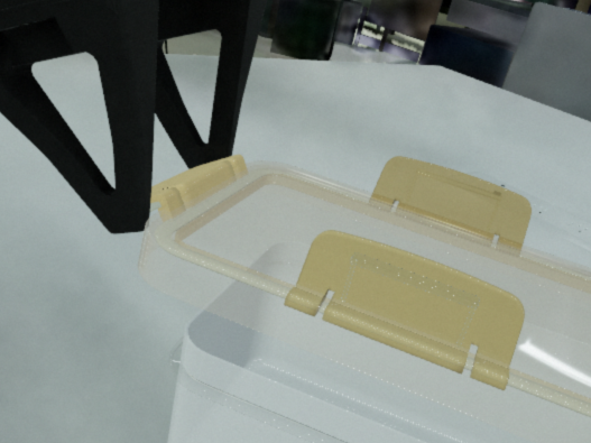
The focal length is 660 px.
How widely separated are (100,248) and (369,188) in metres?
0.279

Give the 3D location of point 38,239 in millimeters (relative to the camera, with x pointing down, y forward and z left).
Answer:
(11, 402, 154)

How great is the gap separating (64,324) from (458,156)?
1.823 ft

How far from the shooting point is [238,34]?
0.859ft

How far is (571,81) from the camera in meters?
1.424

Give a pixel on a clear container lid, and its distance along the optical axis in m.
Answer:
[372,280], 0.185 m

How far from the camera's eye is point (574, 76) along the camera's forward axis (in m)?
1.420

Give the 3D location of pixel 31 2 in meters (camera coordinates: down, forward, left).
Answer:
(-0.059, 0.185, 0.071)

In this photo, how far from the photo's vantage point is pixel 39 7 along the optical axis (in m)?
0.185

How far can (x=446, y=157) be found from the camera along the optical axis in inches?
30.00

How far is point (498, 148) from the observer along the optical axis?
85.4 centimetres

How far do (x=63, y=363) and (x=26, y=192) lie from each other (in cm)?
18.9

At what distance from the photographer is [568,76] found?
1.427 m

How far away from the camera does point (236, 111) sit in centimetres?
27.3
